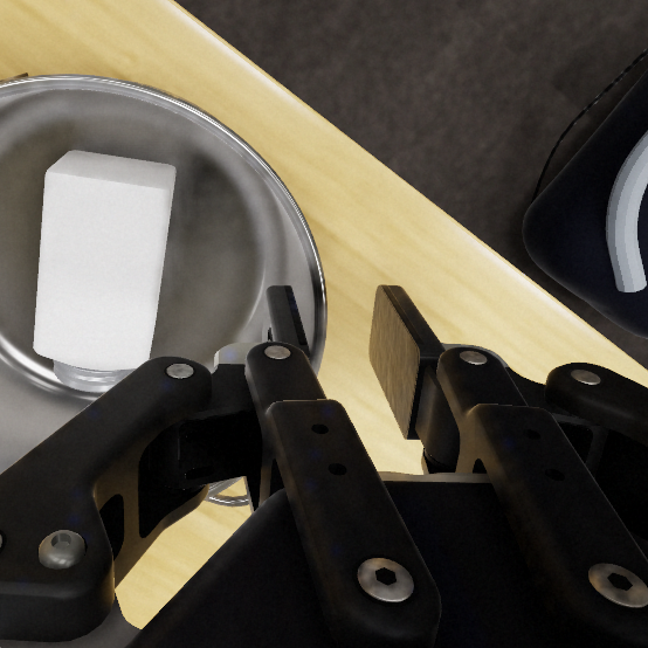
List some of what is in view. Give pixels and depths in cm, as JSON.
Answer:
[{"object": "white bottle", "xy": [116, 206], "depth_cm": 16.5}]

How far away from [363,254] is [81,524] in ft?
0.508

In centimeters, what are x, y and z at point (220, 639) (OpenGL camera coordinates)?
(-1.1, -3.3, -7.2)

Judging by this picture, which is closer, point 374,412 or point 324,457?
point 324,457

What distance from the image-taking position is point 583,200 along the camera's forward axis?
38.71 inches

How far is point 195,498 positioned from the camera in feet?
0.401

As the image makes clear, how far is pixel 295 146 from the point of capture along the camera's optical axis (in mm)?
202

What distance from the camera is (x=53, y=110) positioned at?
0.595 ft

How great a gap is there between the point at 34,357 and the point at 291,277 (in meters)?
0.094

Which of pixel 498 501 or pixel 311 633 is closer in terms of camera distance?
pixel 311 633

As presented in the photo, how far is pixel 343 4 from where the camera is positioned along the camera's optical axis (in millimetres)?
946

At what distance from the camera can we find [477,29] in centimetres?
99.9

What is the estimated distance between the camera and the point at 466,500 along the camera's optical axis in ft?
0.323

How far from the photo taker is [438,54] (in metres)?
1.003

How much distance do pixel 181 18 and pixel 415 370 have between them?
121 millimetres

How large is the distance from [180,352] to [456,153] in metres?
0.932

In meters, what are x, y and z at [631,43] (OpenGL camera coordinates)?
(0.453, 0.426, -1.051)

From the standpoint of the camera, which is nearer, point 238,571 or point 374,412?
point 238,571
